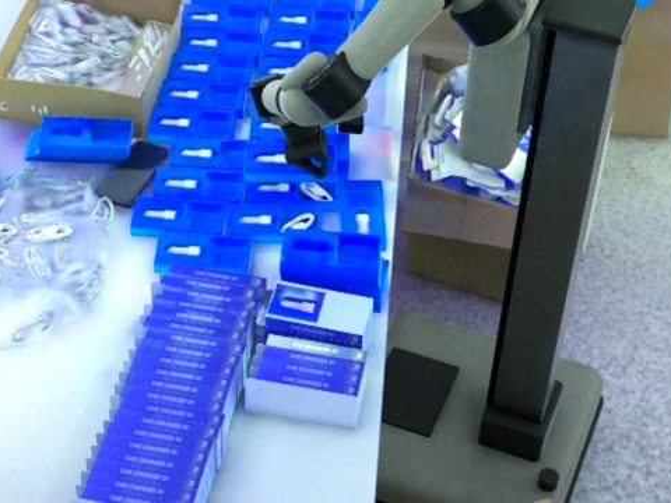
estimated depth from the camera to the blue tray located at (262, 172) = 2.73 m
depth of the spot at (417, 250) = 3.69 m
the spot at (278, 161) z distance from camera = 2.76 m
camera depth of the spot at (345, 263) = 2.57 m
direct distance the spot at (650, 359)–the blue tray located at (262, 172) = 1.26 m
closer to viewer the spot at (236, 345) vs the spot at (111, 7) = The spot at (236, 345)
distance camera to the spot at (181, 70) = 3.04 m
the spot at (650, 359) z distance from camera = 3.59 m
